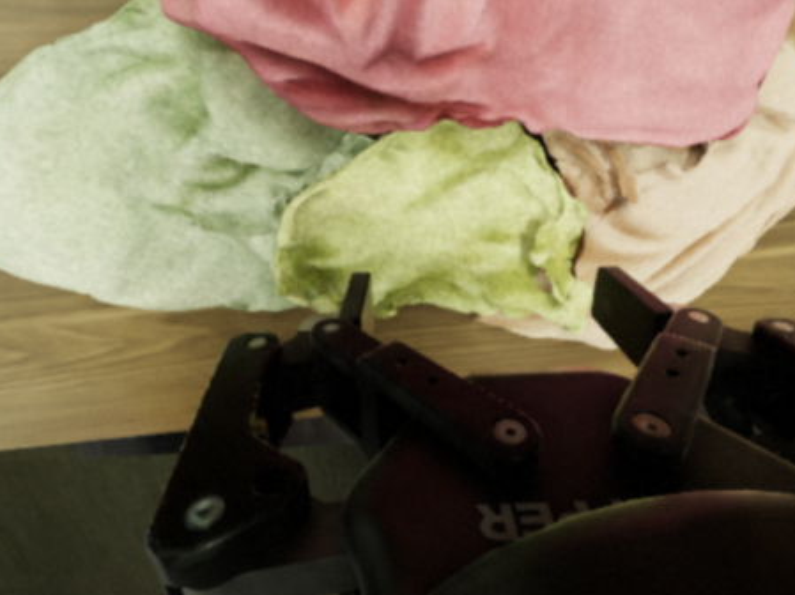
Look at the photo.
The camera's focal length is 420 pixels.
**how much to move the arm left or right and up or down so it lines up with the spot at (769, 154)
[centimeters]**
right 16.8; up 3.8

**How far ahead of the fingertips is the spot at (769, 154), measured along the gripper's pointing direction, in centimeters? Leave out the unit.**
6.9

